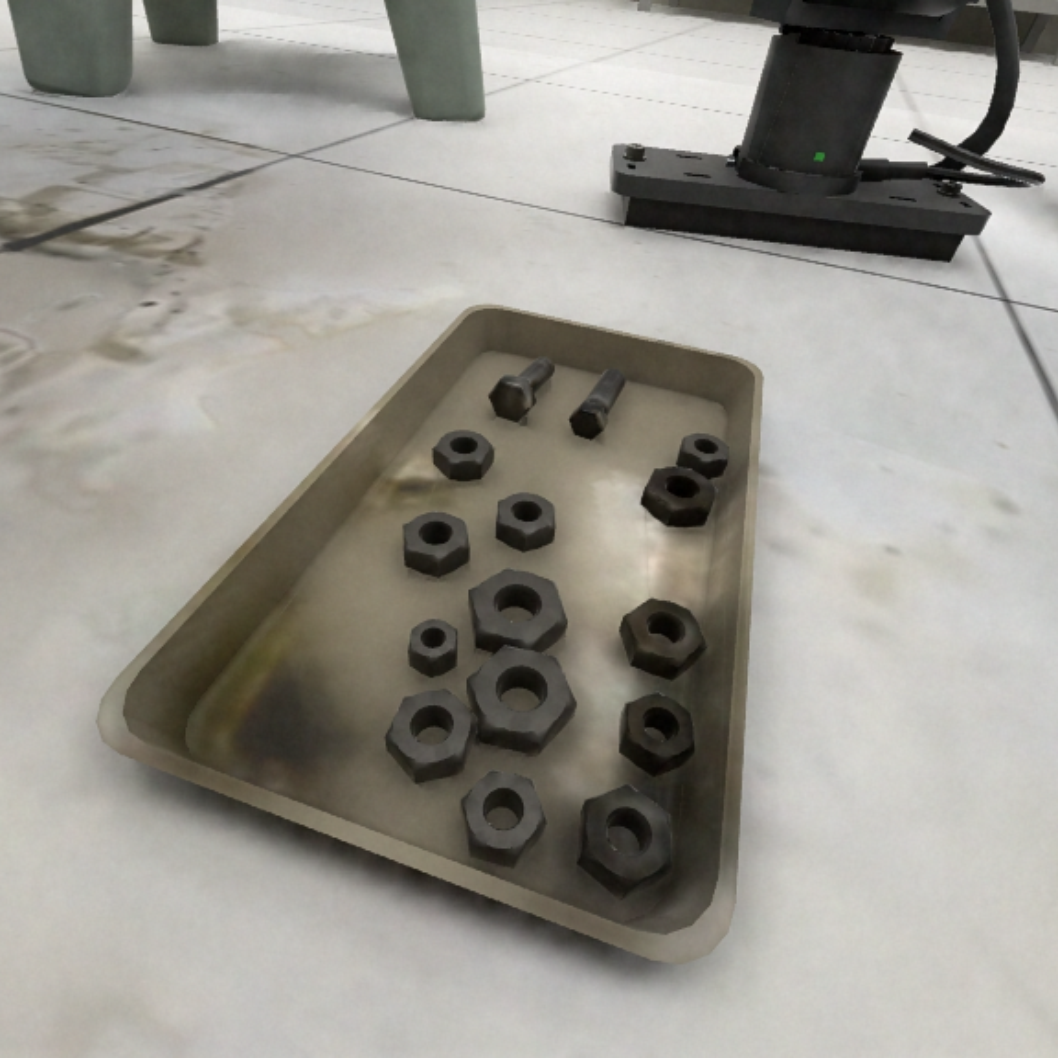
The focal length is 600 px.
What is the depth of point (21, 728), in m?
0.107
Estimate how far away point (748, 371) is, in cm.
18.9
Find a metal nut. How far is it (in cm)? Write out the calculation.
Pixel: (627, 805)
Opposite edges: (578, 842), (672, 842)
Apparent size = 672 - 578 = 94 px
Real size: about 1.4 cm
Depth = focal length * real size / apparent size = 600 * 1.4 / 94 = 8.9 cm
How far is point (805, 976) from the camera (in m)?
0.090
